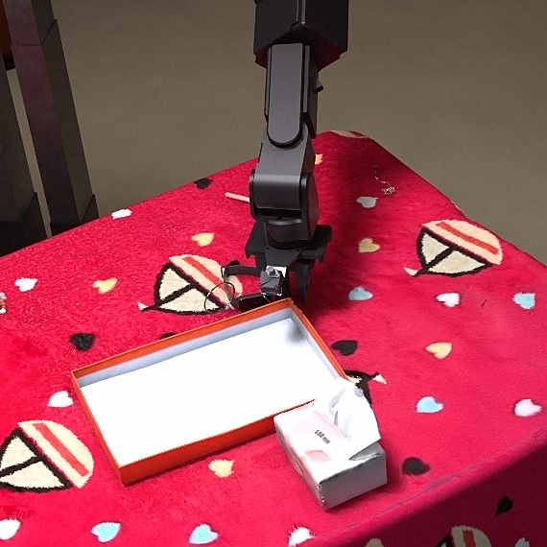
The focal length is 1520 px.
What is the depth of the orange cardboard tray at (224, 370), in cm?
188.3
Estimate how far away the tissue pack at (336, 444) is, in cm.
179.5
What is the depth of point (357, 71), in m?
3.755
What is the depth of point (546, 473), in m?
1.832
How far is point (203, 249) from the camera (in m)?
2.100
